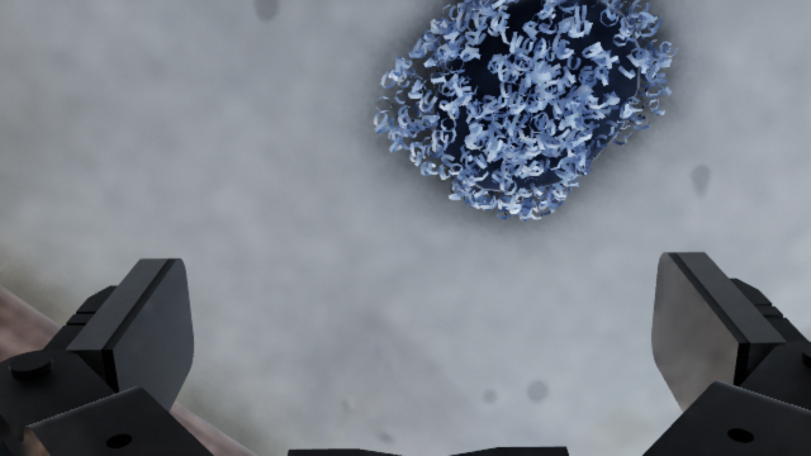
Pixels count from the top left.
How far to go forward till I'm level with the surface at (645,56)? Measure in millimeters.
71 mm

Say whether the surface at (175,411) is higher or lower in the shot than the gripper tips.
lower

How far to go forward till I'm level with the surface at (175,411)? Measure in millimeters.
72 mm

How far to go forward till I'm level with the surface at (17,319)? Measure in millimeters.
67 mm

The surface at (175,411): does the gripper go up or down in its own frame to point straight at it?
down

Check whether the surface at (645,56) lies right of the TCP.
yes

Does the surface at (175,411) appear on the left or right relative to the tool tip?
left

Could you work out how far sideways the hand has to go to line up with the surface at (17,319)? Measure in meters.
0.114 m to the left

